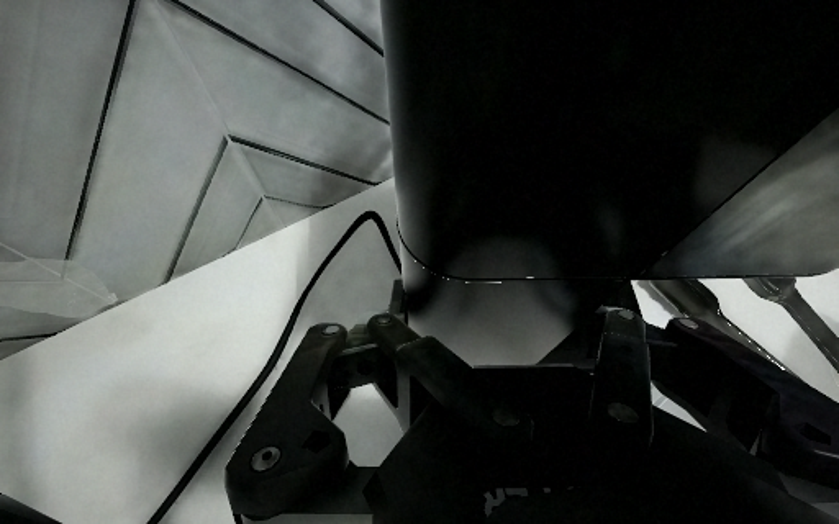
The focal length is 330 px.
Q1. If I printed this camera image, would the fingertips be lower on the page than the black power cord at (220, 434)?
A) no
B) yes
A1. A

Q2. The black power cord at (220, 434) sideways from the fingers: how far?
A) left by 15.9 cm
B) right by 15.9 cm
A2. A

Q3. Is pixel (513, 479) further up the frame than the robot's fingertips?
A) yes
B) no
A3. B

